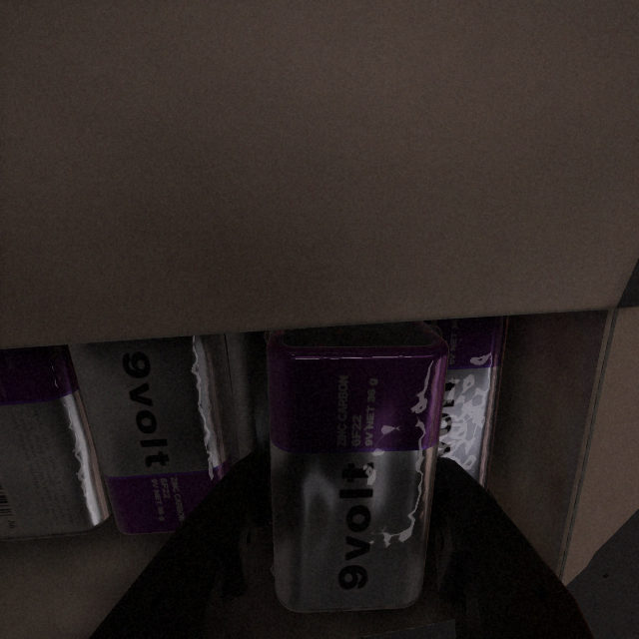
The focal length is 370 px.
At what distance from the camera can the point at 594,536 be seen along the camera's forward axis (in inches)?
2.51

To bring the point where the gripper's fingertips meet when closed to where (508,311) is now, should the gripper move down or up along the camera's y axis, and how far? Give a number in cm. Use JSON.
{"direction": "up", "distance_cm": 2.7}

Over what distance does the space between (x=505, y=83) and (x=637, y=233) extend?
0.075 ft

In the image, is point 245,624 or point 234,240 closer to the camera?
point 234,240

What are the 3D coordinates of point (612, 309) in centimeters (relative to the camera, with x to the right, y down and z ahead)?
(3.6, -0.1, 4.6)

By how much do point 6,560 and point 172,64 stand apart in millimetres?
99

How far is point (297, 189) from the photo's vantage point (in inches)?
1.43

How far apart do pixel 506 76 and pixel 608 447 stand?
0.179ft

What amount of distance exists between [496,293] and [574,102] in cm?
1.9

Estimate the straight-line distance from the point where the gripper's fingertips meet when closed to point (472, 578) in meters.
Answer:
0.025

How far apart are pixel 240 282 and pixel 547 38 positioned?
35 mm

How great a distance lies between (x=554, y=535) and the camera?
62mm

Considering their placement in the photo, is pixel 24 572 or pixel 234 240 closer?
pixel 234 240

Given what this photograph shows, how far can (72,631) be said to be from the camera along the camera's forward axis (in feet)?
0.218

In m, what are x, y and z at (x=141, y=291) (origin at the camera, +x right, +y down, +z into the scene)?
(-0.019, -0.003, 0.041)

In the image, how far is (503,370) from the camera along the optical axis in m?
0.074

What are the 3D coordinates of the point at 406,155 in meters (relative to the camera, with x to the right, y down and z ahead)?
(0.008, -0.016, 0.035)

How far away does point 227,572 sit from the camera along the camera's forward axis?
0.050 metres

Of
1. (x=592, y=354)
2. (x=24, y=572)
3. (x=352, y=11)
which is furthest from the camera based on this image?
(x=24, y=572)

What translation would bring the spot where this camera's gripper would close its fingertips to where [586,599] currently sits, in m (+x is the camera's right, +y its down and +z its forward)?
(0.074, 0.061, 0.047)

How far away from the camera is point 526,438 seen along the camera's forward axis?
2.68 inches

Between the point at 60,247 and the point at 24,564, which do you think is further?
the point at 24,564

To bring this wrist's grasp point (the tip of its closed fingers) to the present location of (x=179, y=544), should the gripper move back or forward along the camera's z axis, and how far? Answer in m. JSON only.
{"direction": "back", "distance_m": 0.020}

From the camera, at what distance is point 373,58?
31 mm

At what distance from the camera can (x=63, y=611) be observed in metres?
0.069

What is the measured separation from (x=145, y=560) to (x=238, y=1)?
93mm

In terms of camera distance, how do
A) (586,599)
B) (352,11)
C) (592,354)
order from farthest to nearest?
(586,599) → (592,354) → (352,11)
